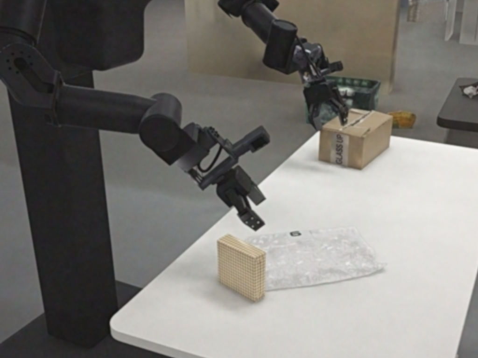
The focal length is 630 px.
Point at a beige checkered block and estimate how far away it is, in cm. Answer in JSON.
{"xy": [242, 268], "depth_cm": 119.0}
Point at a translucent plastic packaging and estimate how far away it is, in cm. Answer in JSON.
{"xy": [349, 256], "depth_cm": 135.8}
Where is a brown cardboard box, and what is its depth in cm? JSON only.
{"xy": [367, 137], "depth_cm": 177.5}
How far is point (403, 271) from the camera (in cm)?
131.5
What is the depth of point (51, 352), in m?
1.918
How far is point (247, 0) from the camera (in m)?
1.846
